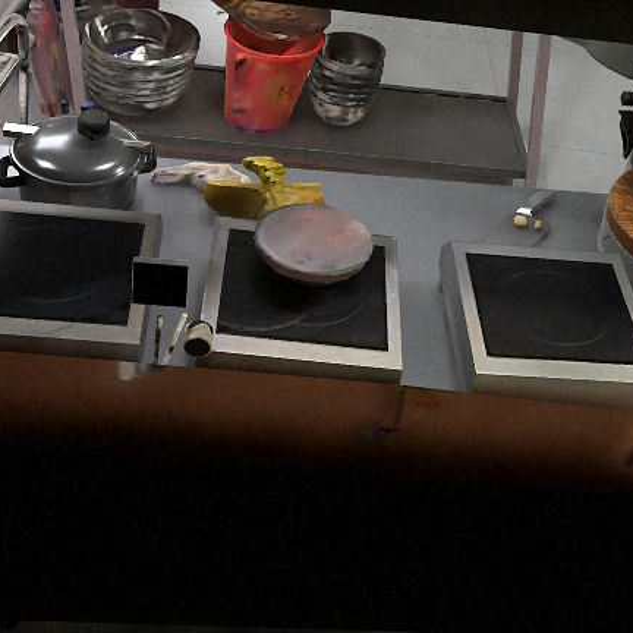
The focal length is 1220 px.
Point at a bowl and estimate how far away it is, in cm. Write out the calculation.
Pixel: (180, 40)
Endpoints: (83, 37), (200, 37)
Apparent span = 200 − 83 = 117 px
True span ≈ 37.3 cm
Depth = focal length × true span / apparent span = 1220 × 37.3 / 117 = 388.9 cm
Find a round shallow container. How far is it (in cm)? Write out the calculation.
Pixel: (308, 249)
Endpoints: (254, 244), (373, 244)
Apparent span = 373 − 254 = 119 px
True span ≈ 21.8 cm
Depth = focal length × true span / apparent span = 1220 × 21.8 / 119 = 223.5 cm
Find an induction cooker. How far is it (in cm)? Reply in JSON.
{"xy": [53, 260], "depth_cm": 215.5}
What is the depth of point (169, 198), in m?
2.58
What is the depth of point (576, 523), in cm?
242.4
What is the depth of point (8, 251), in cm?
215.4
